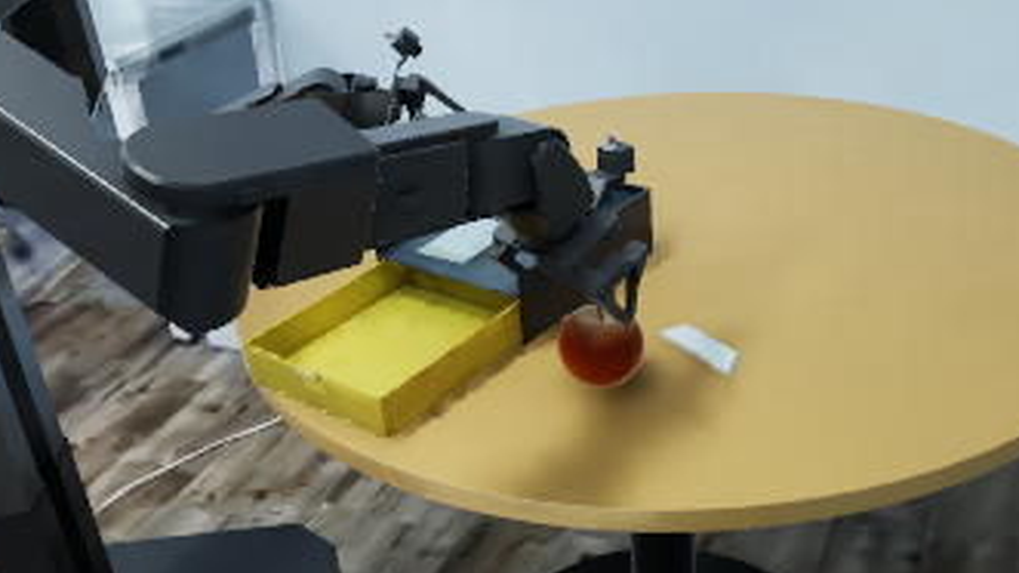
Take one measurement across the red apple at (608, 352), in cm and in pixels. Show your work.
Real span ≈ 8.0 cm
Edge pixels: (560, 332), (639, 365)
Span in the image = √((639 − 560)² + (365 − 332)²) = 86 px
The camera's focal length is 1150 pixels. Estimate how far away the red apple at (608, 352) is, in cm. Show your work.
Depth = focal length × real span ÷ span in the image = 1150 × 8.0 ÷ 86 = 107.0 cm
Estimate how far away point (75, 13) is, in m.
1.27
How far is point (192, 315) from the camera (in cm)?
72.5
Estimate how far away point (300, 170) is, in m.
0.73
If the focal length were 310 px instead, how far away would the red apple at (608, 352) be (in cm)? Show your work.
Depth = focal length × real span ÷ span in the image = 310 × 8.0 ÷ 86 = 28.8 cm
